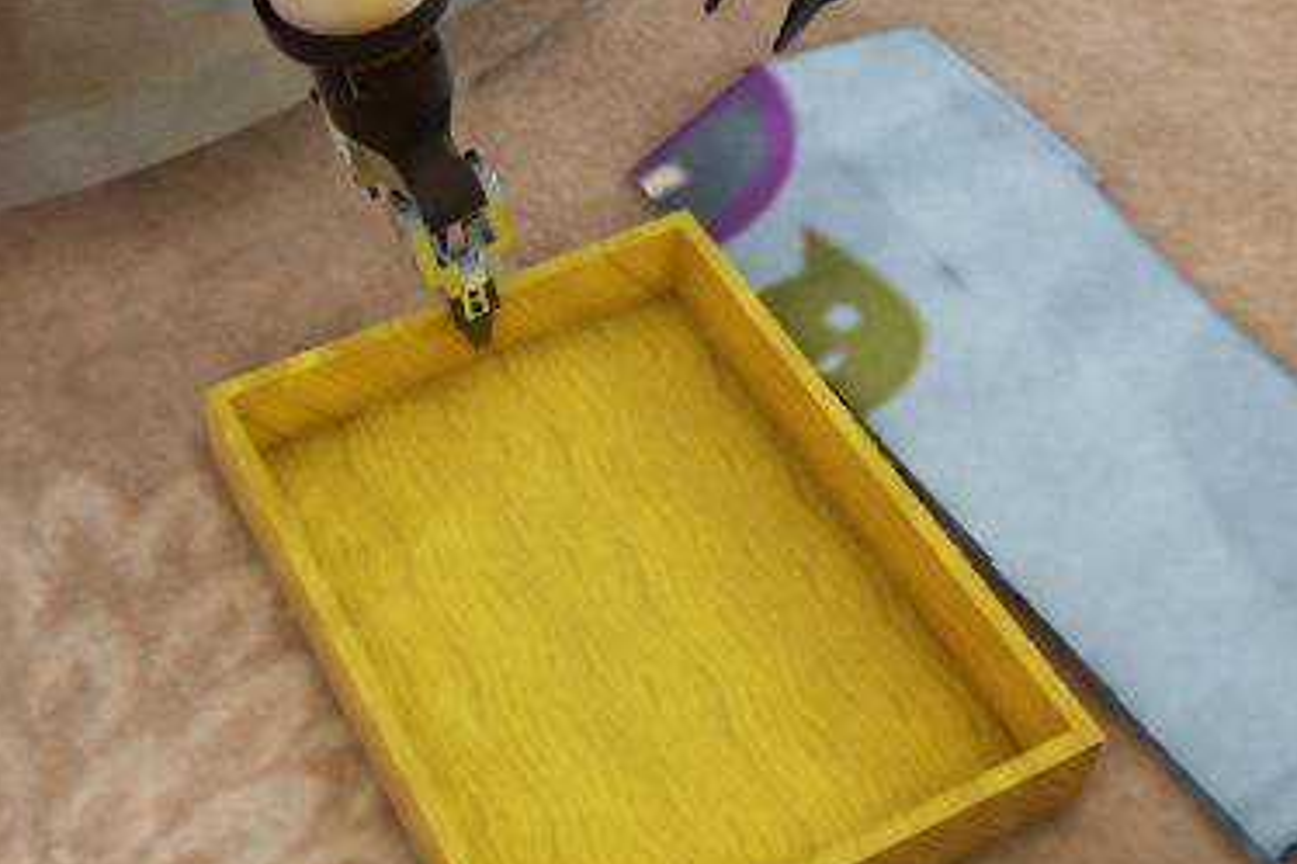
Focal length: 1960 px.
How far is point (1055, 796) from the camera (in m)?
0.697
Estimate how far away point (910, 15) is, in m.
0.990
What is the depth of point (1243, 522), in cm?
77.6
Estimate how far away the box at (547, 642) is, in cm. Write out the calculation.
Real size ≈ 23.0 cm
Edge pixels: (360, 739), (891, 465)
Size in pixels = sqrt((891 - 360)^2 + (739 - 465)^2) = 598 px
Distance = focal length * real size / size in pixels = 1960 * 23.0 / 598 = 75.4 cm
